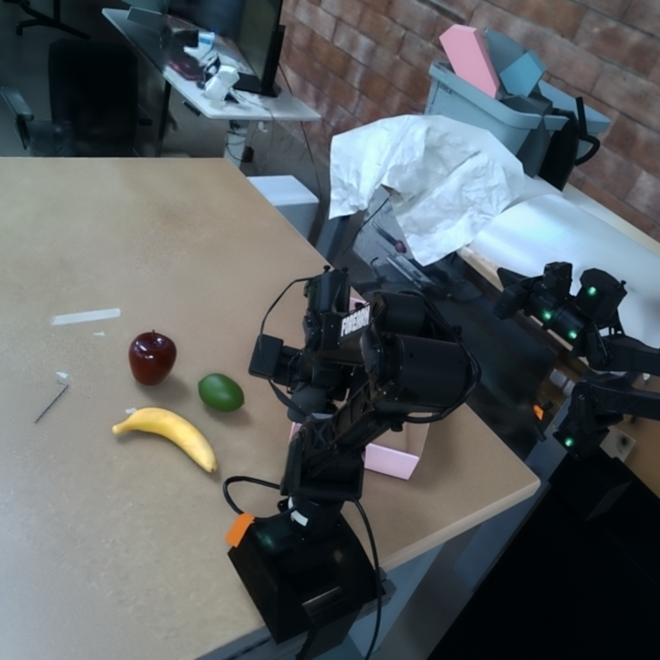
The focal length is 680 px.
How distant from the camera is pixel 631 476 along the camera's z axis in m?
1.336

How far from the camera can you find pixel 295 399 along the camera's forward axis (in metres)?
0.928

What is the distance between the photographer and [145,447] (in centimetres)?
100.4

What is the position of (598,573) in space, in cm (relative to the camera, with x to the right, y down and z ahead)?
(48.3, 43.8, 122.0)

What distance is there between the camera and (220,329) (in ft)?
4.189

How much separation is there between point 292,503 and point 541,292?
2.036ft

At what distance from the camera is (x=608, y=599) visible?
47.56 inches

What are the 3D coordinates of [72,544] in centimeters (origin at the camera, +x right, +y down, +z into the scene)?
(-32.3, 26.9, 85.0)

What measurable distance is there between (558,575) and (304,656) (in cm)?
64.1

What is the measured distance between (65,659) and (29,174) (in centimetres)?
111.8

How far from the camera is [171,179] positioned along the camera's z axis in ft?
5.558

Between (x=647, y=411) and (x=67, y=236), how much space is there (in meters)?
1.120

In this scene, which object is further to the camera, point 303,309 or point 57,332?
point 303,309

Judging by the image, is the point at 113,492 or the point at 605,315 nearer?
the point at 113,492

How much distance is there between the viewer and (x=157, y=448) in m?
1.009

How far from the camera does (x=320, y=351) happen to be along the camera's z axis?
792 mm

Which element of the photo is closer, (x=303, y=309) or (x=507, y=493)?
(x=507, y=493)

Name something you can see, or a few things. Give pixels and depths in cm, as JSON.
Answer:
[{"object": "dark red apple", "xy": [154, 353], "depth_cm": 105.3}, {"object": "green lime", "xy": [221, 389], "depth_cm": 106.9}, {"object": "yellow banana", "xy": [166, 428], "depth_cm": 101.3}]
